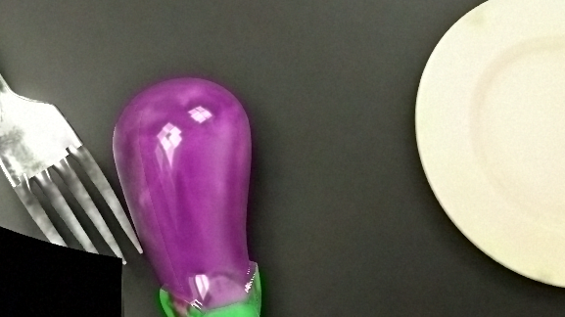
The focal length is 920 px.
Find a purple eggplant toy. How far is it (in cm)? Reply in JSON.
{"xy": [185, 169], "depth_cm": 24.4}
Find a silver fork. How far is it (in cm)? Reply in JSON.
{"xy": [32, 149], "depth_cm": 28.0}
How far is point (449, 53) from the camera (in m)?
0.289
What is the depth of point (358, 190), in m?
0.281
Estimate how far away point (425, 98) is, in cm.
28.5
